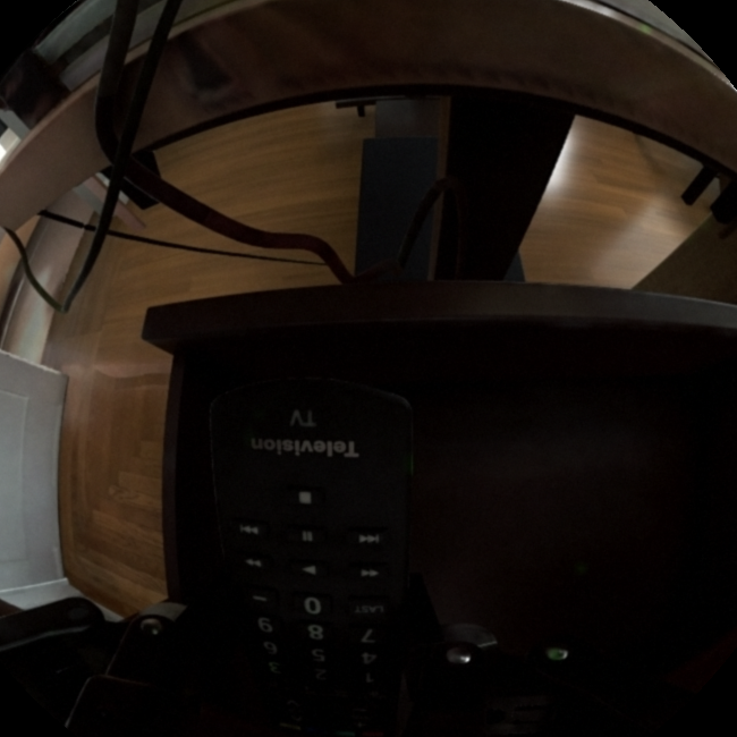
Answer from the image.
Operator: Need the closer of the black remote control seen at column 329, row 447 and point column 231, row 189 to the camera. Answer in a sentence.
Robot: Pretty sure it's the black remote control seen at column 329, row 447.
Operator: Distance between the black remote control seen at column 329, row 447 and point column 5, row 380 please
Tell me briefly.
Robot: Around 1287 mm.
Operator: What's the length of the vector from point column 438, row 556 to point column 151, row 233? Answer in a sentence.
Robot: They're about 1393 mm apart.
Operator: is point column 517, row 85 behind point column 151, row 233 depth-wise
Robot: No
